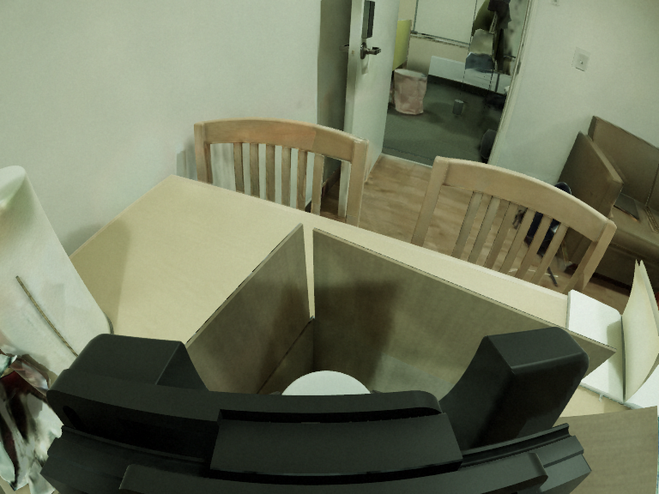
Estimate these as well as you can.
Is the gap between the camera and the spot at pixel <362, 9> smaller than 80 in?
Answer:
Yes.
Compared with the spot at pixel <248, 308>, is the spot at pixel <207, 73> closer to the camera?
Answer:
No.
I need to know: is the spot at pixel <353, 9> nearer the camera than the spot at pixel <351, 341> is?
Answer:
No.
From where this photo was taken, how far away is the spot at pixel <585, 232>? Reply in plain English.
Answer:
The estimated depth of the spot at pixel <585, 232> from the camera is 24 in.
